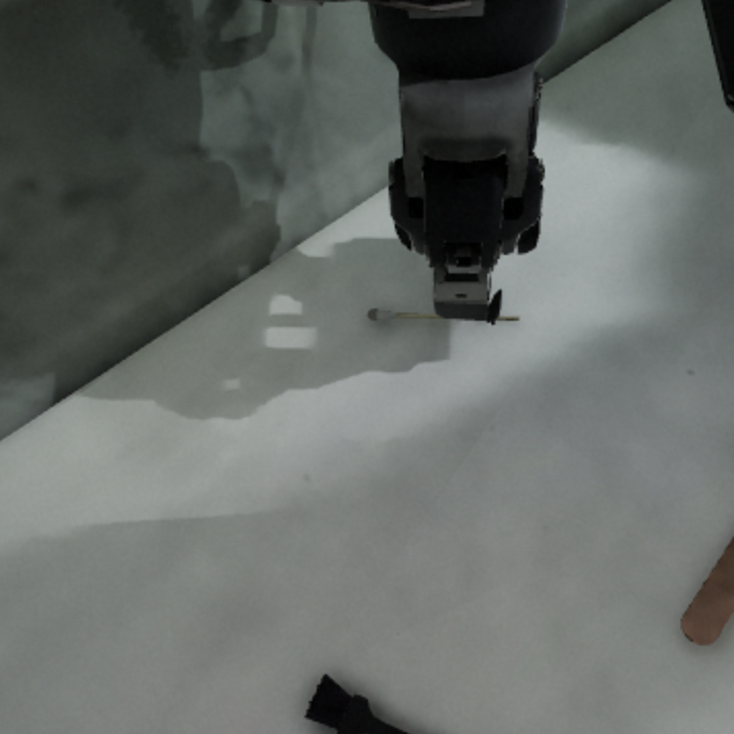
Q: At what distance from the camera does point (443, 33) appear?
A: 21.0 cm
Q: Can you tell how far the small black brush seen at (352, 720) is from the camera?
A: 26.2 cm
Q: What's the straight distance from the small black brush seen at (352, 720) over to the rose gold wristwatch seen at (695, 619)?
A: 12.5 cm
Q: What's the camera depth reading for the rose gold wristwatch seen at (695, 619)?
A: 27.1 cm
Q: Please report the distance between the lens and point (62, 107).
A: 28.1 cm
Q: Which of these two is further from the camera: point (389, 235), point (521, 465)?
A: point (389, 235)
